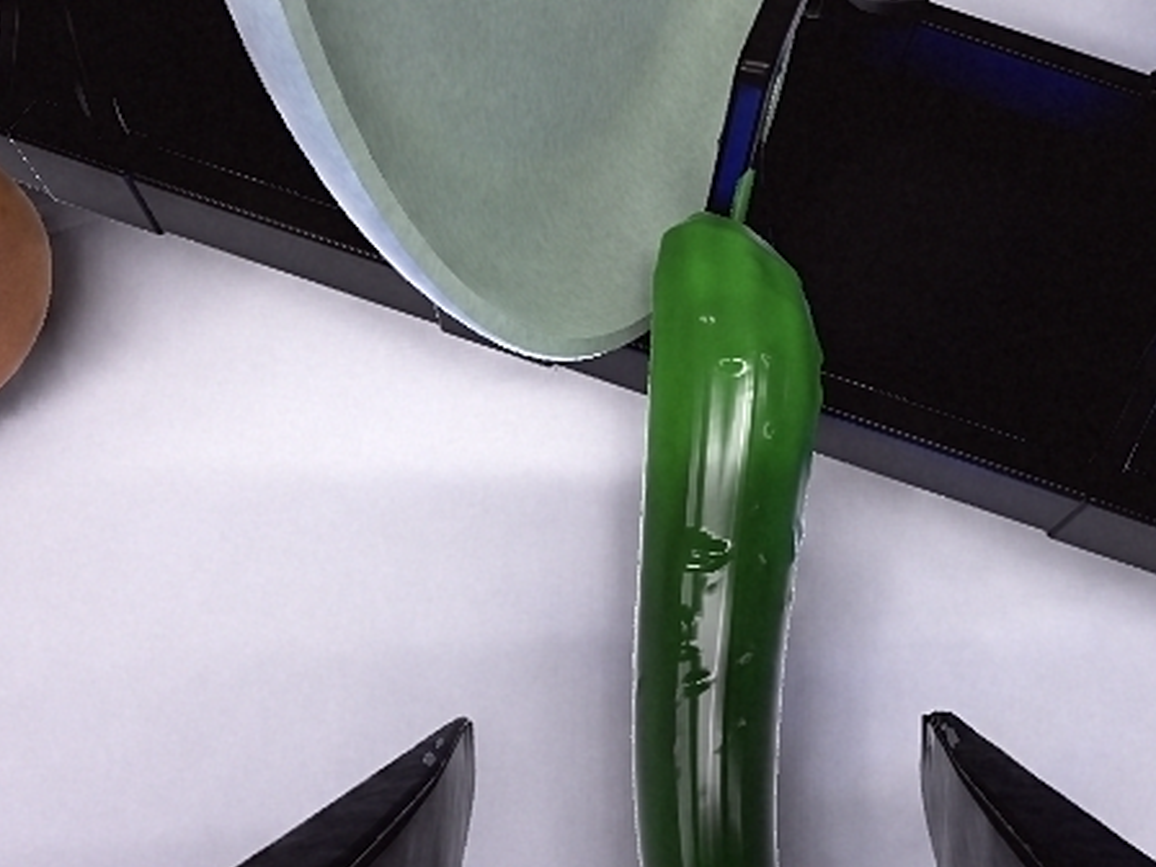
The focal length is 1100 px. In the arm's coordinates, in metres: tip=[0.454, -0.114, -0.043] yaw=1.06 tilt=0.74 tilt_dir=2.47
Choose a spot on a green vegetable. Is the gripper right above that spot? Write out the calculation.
Green vegetable: at (749, 347)
Spot straight below the gripper: (662, 819)
Gap right in the picture ≈ 0.011 m
Gap up in the picture ≈ 0.070 m
Picture right, in the arm's axes = (cos(yaw), sin(yaw)) = (cos(1.06), sin(1.06)) = (0.489, 0.872)
Picture up, in the arm's axes = (-sin(yaw), cos(yaw)) = (-0.872, 0.489)
Move = gap right × picture right + gap up × picture up = 0.011 × (0.489, 0.872) + 0.070 × (-0.872, 0.489) = (-0.056, 0.044) m
New position = tip + move = (0.454, -0.114) + (-0.056, 0.044) = (0.398, -0.070) m
Distance to move = √((-0.056)² + 0.044²) = 0.071 m
Lined up (within 0.02 m)? 0.071 ≥ 0.02, so no
